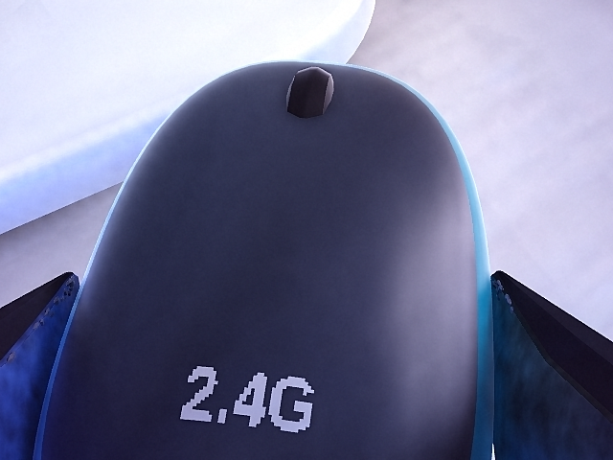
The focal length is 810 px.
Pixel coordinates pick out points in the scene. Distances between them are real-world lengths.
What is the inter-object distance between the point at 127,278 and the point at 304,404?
0.027 metres

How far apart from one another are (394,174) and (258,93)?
24mm

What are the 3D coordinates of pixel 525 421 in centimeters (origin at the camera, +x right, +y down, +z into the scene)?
(2.6, 2.2, 9.4)

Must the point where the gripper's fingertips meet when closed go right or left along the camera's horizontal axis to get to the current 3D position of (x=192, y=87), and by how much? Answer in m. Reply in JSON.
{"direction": "left", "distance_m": 0.020}

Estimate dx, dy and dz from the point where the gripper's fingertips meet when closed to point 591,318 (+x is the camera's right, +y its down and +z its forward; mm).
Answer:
(74, 9, 82)

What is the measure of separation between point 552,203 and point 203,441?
156 mm

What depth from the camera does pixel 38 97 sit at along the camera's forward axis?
6.33 inches

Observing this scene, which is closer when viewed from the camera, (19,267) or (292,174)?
(292,174)

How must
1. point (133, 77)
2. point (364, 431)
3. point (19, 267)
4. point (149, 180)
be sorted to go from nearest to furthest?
1. point (364, 431)
2. point (149, 180)
3. point (133, 77)
4. point (19, 267)

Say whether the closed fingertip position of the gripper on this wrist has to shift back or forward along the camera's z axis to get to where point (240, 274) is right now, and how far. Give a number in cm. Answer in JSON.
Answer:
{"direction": "back", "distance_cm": 2.7}

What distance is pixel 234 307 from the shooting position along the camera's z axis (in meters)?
0.087

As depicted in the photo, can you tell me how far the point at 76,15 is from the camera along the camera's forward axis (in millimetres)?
171

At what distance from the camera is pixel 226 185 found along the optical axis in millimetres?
98

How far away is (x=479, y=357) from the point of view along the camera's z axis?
95 mm

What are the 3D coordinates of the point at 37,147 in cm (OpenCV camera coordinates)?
(-5.1, -1.6, 15.5)

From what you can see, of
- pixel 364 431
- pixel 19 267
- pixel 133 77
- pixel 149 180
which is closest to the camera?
pixel 364 431

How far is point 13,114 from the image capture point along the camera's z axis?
0.159 meters

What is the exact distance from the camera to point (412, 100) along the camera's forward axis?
0.116 metres

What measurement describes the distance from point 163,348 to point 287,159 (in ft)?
0.095

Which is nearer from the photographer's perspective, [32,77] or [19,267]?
[32,77]

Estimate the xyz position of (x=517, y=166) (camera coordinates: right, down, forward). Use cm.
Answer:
(5.8, -1.7, 22.0)

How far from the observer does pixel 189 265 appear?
0.299ft

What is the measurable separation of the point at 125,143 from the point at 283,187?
0.236ft

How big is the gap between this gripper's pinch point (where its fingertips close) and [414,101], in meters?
0.036

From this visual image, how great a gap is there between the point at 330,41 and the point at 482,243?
7.9 centimetres

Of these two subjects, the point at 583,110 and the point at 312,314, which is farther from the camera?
the point at 583,110

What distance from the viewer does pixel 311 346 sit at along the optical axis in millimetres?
84
